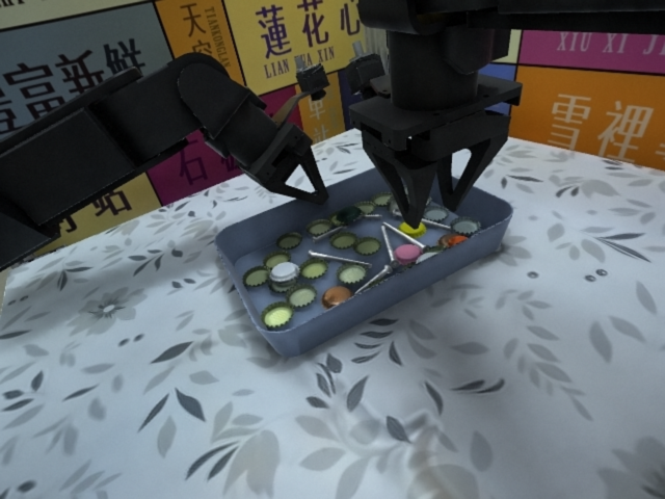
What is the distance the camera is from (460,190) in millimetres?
301

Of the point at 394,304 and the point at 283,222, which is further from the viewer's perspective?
the point at 283,222

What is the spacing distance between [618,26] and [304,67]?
0.330 meters

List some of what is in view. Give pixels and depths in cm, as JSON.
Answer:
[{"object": "pale green bottle cap", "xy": [353, 274], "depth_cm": 37.6}, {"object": "white bottle cap", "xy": [287, 271], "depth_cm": 37.8}]

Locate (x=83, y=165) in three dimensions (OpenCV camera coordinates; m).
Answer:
(-0.218, -0.073, 0.327)

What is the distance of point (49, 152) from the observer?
31.6 centimetres

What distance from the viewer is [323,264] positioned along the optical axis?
394 millimetres

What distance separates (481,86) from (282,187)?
0.729 ft

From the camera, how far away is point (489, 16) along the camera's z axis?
0.166 metres

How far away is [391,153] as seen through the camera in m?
0.254

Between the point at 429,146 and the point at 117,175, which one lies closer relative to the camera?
the point at 429,146

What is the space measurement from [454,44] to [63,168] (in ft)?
1.068

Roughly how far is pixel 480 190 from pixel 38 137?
40.8 cm

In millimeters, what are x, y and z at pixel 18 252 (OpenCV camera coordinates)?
(-290, 2, 345)

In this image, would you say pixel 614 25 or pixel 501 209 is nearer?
pixel 614 25

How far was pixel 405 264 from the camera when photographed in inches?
14.79

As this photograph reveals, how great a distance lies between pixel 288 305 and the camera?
35.1 cm

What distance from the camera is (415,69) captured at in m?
0.224
